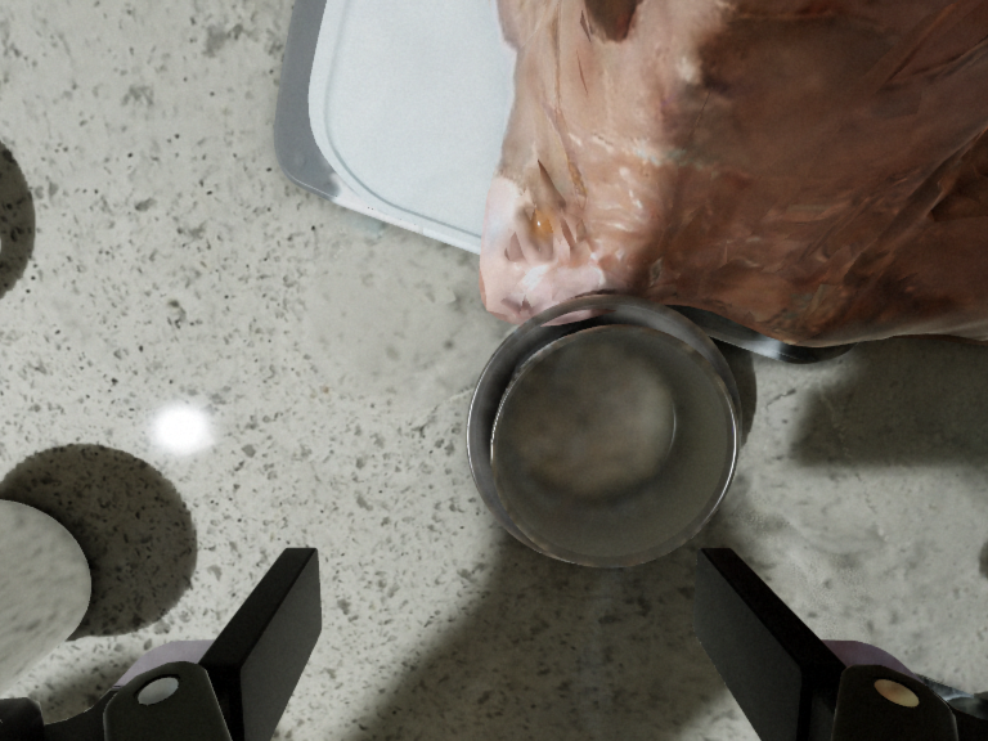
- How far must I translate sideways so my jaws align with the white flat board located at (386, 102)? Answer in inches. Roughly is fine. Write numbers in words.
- Two inches to the left
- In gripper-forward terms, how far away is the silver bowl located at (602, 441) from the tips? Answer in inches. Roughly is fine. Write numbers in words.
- Five inches
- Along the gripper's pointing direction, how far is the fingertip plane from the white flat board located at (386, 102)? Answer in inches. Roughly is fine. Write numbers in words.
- Five inches
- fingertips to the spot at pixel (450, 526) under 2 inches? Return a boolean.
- False
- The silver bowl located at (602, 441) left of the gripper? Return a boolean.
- False
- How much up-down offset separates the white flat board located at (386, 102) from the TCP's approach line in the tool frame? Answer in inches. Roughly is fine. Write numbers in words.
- Six inches up
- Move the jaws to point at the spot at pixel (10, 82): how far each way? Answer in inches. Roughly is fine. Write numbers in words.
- Nine inches to the left, seven inches up
